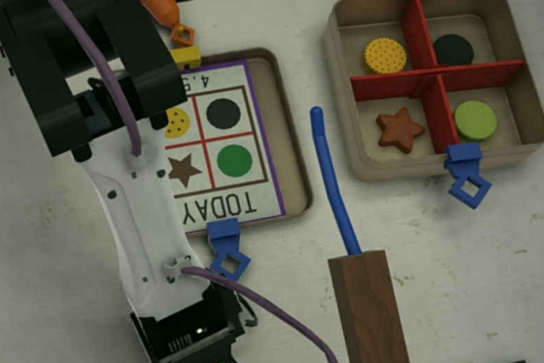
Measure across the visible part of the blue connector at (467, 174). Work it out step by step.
True span ≈ 6.4 cm
Endpoints: (462, 143), (473, 210)
Apparent span = √((473 - 462)² + (210 - 143)²) = 68 px
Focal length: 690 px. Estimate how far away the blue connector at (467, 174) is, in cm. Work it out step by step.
Depth = focal length · true span / apparent span = 690 · 6.4 / 68 = 64.9 cm
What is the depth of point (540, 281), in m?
0.67
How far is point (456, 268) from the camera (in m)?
0.68
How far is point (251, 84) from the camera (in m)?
0.73
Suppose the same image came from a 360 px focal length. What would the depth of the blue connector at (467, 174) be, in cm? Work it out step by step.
Depth = focal length · true span / apparent span = 360 · 6.4 / 68 = 33.9 cm
